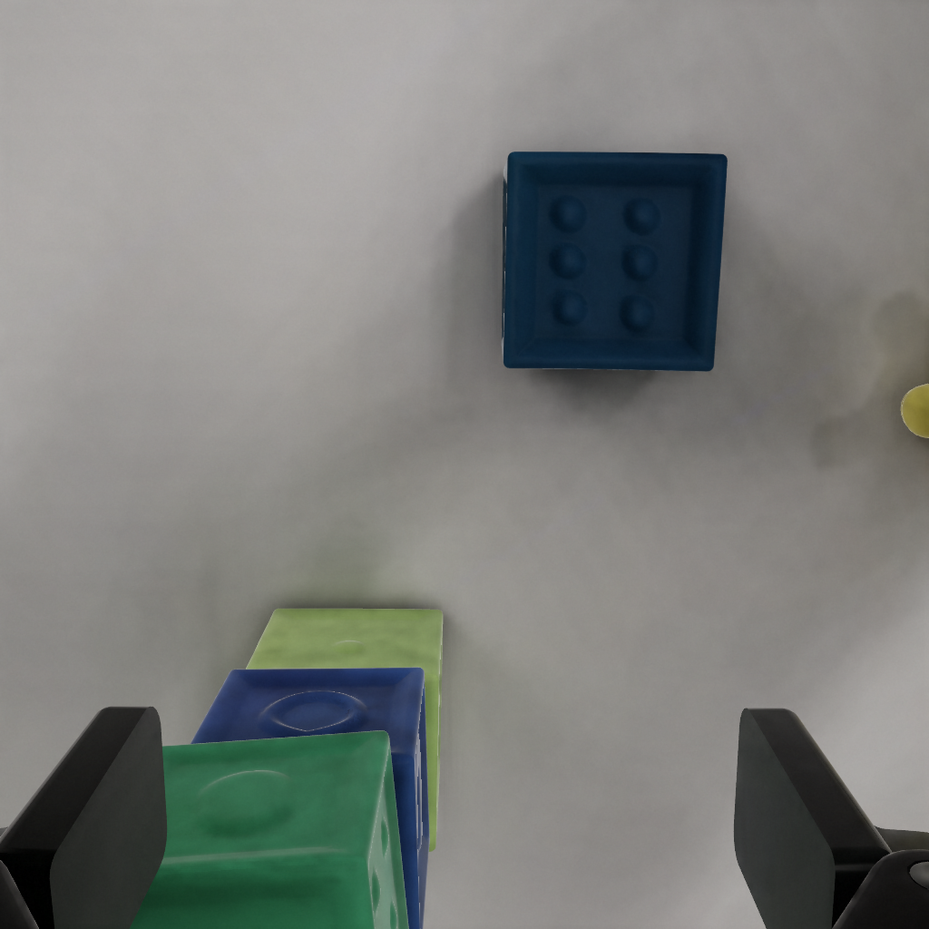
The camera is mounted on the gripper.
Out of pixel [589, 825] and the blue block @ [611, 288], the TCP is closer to the blue block @ [611, 288].
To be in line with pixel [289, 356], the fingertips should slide 2.0 inches to the left.
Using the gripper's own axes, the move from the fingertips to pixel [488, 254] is 0.4 inches to the right, 2.4 inches up and 7.5 inches forward.
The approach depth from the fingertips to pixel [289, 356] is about 7.5 inches.
